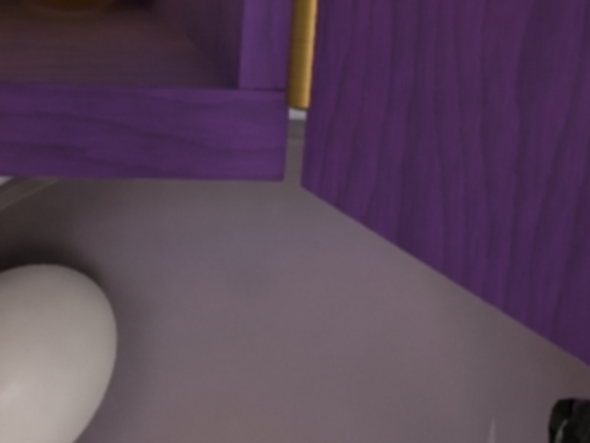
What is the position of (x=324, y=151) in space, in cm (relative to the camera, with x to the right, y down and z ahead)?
(0.4, -1.0, 21.2)

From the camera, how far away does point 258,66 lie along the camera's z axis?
21.7cm

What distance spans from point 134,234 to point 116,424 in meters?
0.051

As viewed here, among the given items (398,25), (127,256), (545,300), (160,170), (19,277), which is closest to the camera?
(545,300)

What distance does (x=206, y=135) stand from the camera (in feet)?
0.715

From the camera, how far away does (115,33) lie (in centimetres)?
26.3

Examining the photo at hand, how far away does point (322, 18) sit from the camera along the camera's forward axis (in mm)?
210

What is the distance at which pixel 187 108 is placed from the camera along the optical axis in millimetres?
216

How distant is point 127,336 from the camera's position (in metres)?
0.372

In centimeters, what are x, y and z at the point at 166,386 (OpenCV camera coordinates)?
(-3.3, 4.2, 37.8)

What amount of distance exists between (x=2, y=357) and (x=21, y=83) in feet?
0.417

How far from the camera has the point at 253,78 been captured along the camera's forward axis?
0.217 meters

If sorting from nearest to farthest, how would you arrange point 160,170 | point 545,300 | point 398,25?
point 545,300 → point 398,25 → point 160,170

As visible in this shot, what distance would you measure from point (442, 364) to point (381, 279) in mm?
30

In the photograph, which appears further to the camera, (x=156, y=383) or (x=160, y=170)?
(x=156, y=383)

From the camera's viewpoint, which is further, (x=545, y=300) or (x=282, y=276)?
(x=282, y=276)

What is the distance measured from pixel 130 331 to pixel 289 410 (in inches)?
1.90

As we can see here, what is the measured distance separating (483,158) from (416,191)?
0.017 m

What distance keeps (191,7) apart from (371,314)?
14.6 cm

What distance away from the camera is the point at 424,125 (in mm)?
184

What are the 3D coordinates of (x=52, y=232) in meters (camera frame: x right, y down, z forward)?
(-0.060, 0.003, 0.360)

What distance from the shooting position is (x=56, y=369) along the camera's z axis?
32.7 centimetres
